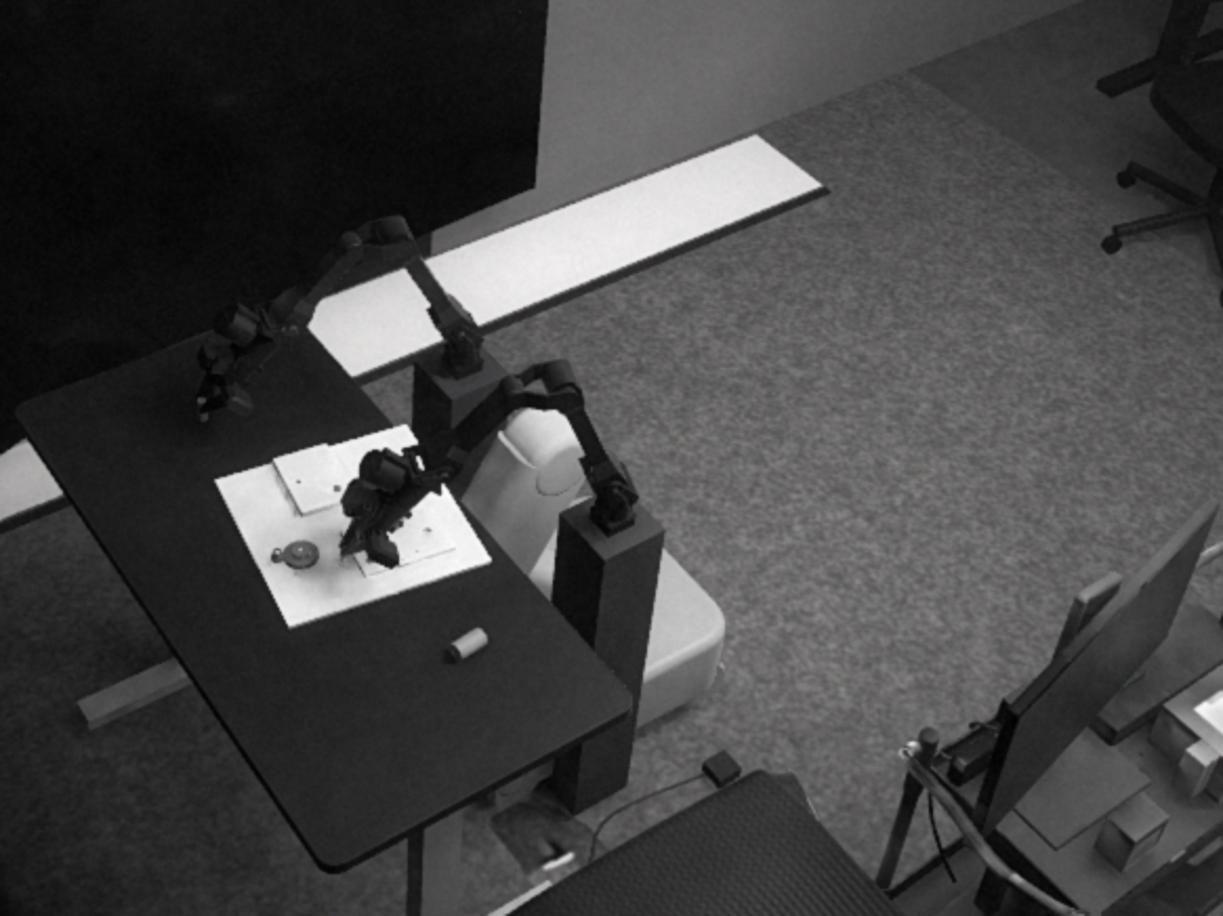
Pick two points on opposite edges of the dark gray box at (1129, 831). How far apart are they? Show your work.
Actual size ≈ 11.6 cm
Edges: (1105, 857), (1157, 804)
Size in the image = sqrt((1157 - 1105)^2 + (857 - 804)^2) = 74 px
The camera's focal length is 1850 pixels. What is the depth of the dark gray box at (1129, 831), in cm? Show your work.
Distance = focal length * actual size / size in the image = 1850 * 11.6 / 74 = 290.0 cm
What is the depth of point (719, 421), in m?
4.795
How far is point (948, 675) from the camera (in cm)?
420.3
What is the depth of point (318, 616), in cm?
317.3
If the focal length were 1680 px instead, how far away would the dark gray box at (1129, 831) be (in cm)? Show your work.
Distance = focal length * actual size / size in the image = 1680 * 11.6 / 74 = 263.4 cm
